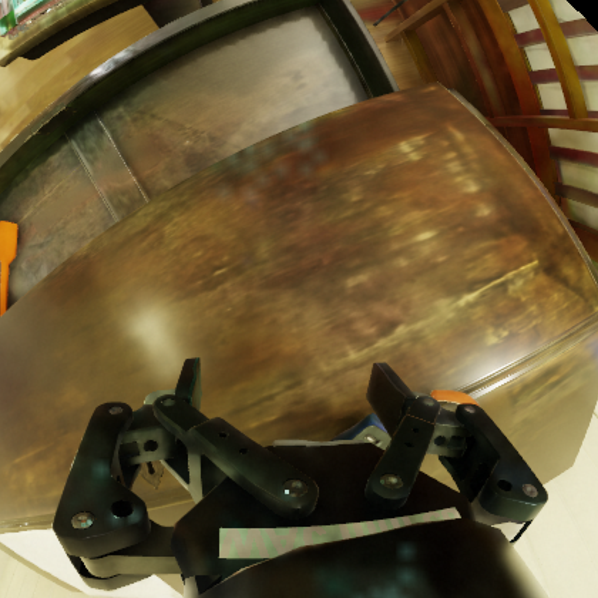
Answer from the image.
| depth of the spatula scraper seen at (3, 229) | 0.445 metres |
| depth of the surface at (127, 56) | 0.335 metres |
| depth of the surface at (20, 262) | 0.483 metres |
| depth of the surface at (281, 16) | 0.412 metres |
| depth of the surface at (471, 305) | 0.267 metres |
| depth of the surface at (593, 291) | 0.247 metres |
| the surface at (116, 237) distance from lens | 0.370 metres |
